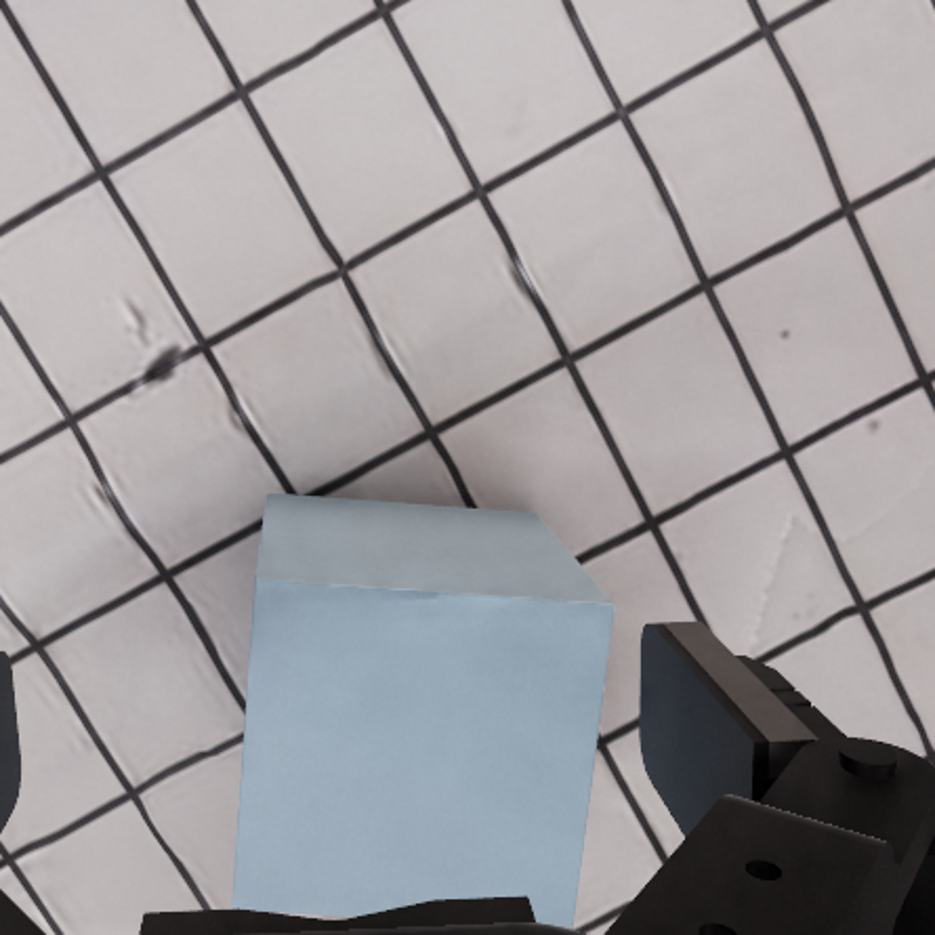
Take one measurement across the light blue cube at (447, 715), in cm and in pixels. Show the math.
Physical size ≈ 6.9 cm
Endpoints: (246, 700), (598, 727)
Apparent size = √((598 - 246)² + (727 - 700)²) = 353 px
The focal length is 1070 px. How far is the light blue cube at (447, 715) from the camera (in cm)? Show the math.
Depth = focal length × physical size / apparent size = 1070 × 6.9 / 353 = 20.9 cm
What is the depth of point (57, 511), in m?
0.269
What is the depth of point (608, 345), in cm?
26.5
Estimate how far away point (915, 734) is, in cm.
28.6
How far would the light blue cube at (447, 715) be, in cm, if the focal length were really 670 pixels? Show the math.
Depth = focal length × physical size / apparent size = 670 × 6.9 / 353 = 13.1 cm
